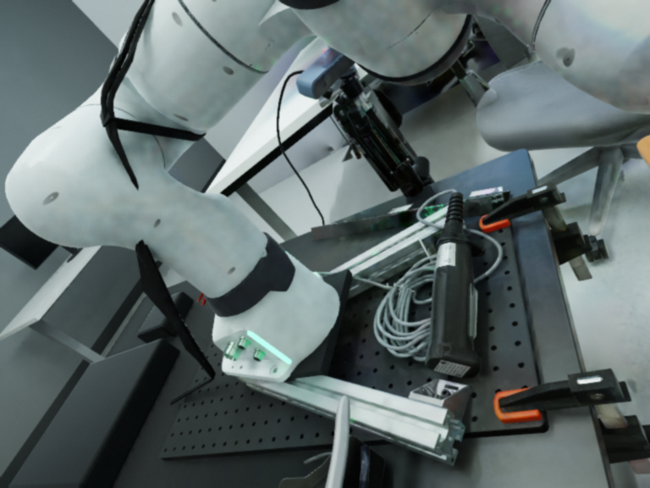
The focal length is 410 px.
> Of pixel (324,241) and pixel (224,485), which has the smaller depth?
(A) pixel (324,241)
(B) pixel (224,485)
(B) pixel (224,485)
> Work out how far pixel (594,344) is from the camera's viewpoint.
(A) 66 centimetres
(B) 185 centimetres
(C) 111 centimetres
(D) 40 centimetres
(C) 111 centimetres
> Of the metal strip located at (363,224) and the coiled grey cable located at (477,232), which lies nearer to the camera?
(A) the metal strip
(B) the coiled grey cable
(B) the coiled grey cable
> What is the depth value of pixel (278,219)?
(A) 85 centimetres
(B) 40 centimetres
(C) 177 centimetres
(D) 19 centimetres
(C) 177 centimetres
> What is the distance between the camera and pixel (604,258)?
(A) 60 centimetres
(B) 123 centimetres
(B) 123 centimetres
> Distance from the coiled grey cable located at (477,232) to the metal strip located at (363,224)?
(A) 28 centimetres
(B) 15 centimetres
(A) 28 centimetres
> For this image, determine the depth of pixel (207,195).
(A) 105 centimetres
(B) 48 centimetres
(B) 48 centimetres
